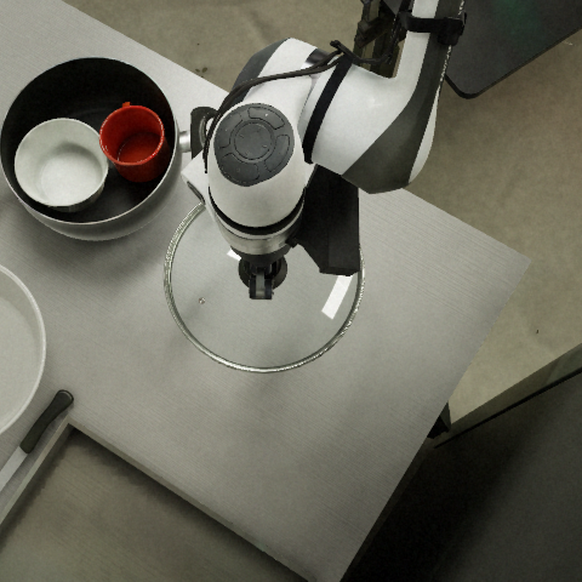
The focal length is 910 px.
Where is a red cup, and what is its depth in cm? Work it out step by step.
Position in the image: (142, 143)
Edge pixels: (112, 112), (161, 173)
Size in the image = √((161 − 112)² + (173 − 112)²) = 78 px
Physical size ≈ 11.0 cm
Distance = focal length × physical size / size in the image = 910 × 11.0 / 78 = 128.3 cm
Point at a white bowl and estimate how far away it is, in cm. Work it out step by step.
Position in the image: (74, 153)
Edge pixels: (19, 143), (104, 182)
Size in the image = √((104 − 19)² + (182 − 143)²) = 94 px
Physical size ≈ 13.4 cm
Distance = focal length × physical size / size in the image = 910 × 13.4 / 94 = 129.7 cm
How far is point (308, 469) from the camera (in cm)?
118.4
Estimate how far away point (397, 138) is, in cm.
78.0
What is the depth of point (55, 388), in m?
1.243
